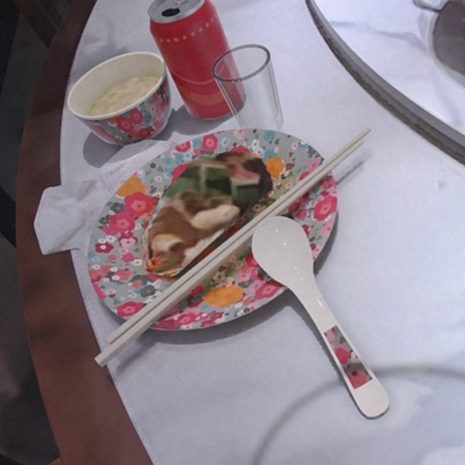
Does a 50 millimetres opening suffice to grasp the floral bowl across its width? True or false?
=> False
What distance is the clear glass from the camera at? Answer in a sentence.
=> The scene depth at the clear glass is 494 millimetres.
